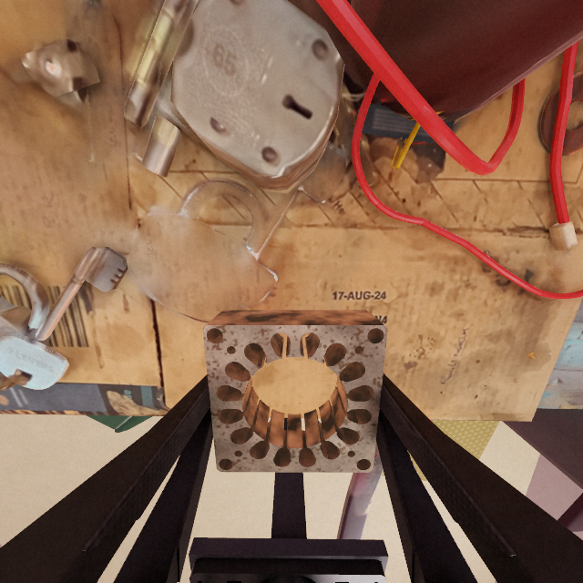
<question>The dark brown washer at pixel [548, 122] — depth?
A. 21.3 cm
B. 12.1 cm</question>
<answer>B.</answer>
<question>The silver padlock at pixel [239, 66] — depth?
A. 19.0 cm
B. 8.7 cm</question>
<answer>B.</answer>
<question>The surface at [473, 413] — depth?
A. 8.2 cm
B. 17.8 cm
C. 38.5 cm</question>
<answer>B.</answer>
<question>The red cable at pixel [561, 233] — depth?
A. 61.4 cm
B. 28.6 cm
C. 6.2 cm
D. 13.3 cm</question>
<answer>D.</answer>
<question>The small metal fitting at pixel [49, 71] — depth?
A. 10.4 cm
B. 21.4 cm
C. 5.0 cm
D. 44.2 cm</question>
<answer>A.</answer>
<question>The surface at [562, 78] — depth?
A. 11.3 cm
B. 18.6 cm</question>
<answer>A.</answer>
